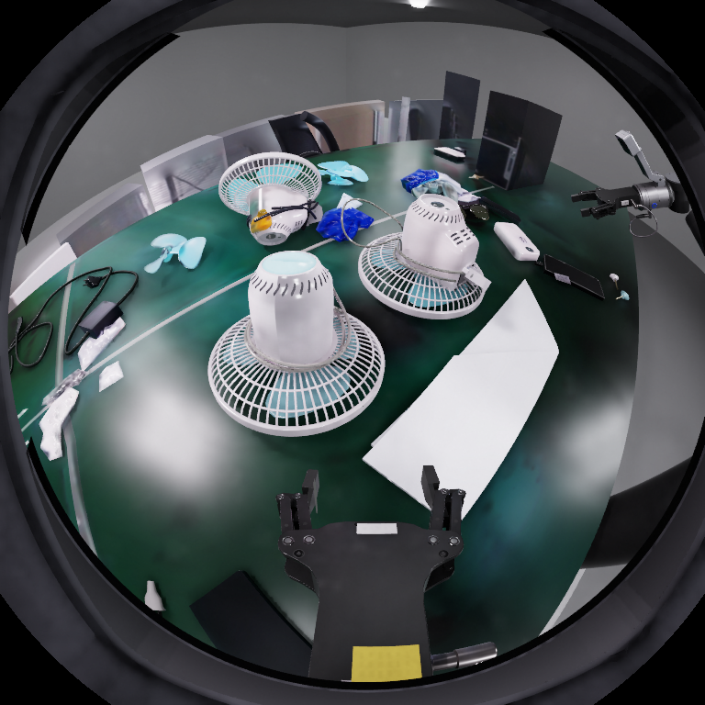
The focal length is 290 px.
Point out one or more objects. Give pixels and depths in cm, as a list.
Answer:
- black box (501, 154): 74.5 cm
- black chair (301, 139): 118.7 cm
- black phone (551, 266): 51.7 cm
- white sheet (503, 369): 35.4 cm
- white desk fan (452, 248): 35.9 cm

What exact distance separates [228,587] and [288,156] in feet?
2.040

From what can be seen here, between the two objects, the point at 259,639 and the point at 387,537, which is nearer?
the point at 387,537

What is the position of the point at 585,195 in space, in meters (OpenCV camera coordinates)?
(0.498, -0.335, 0.427)

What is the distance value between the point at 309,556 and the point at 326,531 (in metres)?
0.018

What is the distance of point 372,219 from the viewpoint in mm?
602

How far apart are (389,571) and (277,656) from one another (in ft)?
0.693

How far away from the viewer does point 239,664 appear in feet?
0.027

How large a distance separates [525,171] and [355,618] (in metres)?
1.222

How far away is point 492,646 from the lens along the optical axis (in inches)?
2.51

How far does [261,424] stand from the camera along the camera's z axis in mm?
270

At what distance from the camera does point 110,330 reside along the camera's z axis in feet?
1.323

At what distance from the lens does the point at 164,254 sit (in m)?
0.494

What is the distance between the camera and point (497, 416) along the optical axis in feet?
1.040

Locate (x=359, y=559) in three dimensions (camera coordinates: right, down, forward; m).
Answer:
(0.003, 0.093, 0.110)

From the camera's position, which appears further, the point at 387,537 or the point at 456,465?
the point at 456,465

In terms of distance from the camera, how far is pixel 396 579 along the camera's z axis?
0.098 meters
